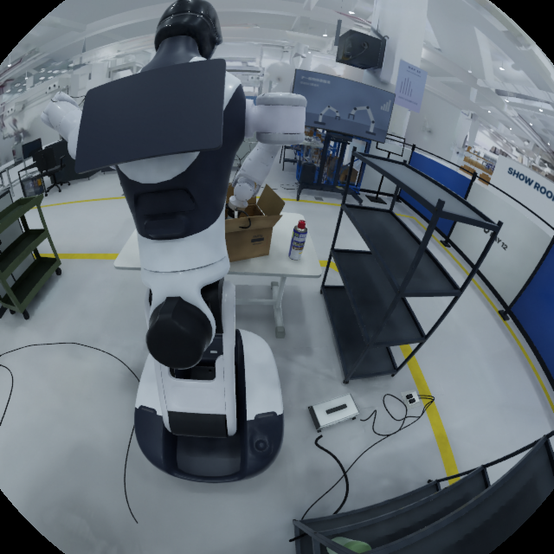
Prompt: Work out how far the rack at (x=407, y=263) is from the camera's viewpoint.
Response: 98.7 centimeters

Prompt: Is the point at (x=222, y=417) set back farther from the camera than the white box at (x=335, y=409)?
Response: No

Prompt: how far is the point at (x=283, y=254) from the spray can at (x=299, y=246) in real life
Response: 11.1 centimeters

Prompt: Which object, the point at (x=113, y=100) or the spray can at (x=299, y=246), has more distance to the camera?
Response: The spray can at (x=299, y=246)

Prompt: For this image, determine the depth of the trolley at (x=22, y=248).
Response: 120.9 centimeters

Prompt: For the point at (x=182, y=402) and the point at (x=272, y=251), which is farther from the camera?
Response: The point at (x=272, y=251)

